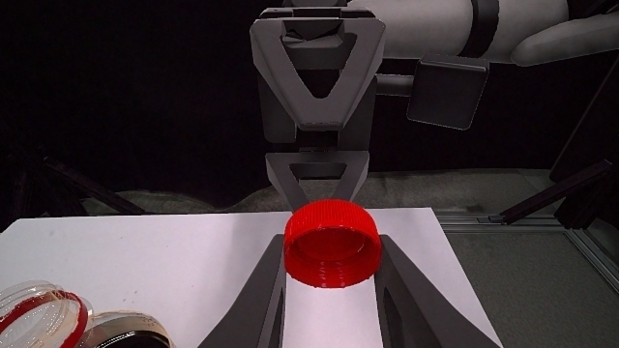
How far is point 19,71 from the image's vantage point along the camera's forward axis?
3.159 feet

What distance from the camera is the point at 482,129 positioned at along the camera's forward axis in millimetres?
1324

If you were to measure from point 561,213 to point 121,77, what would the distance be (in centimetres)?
179.8

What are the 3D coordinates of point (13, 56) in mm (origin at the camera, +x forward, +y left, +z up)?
(936, 962, 381)

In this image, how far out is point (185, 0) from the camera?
0.790 m

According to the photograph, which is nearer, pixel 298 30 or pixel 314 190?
pixel 298 30

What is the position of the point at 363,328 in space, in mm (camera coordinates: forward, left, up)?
(239, -45, -128)

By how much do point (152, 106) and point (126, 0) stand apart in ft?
1.110

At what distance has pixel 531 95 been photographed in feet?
4.012

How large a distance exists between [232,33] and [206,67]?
0.144 m

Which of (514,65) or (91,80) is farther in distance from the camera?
(514,65)

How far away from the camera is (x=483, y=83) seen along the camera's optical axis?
173 mm

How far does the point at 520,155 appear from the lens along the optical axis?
1.406 metres

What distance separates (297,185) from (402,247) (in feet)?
0.632

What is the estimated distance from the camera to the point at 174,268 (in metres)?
0.287

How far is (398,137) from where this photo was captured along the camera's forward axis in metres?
1.321

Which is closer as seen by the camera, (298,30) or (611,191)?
(298,30)
